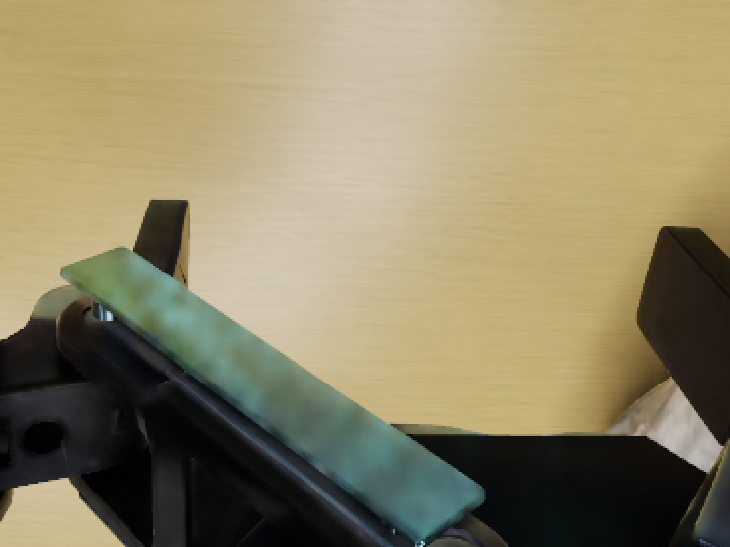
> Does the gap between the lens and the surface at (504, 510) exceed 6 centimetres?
Yes.
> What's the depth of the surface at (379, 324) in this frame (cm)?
43.8 centimetres.
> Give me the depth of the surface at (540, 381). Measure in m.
0.469 metres.
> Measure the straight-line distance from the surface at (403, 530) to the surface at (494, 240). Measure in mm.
356 millimetres.
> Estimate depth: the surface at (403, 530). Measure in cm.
7.2 centimetres.
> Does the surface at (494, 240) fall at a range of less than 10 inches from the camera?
No.
